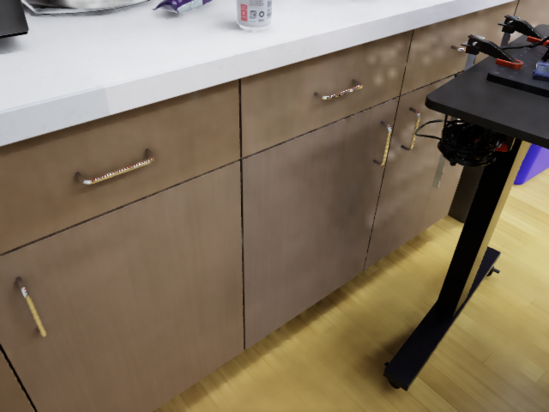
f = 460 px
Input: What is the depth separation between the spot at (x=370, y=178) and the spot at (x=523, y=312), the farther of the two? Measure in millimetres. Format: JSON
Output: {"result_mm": 283}
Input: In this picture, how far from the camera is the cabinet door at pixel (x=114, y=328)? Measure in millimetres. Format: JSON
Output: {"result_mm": 800}
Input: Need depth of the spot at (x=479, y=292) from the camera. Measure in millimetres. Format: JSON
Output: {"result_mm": 1459}
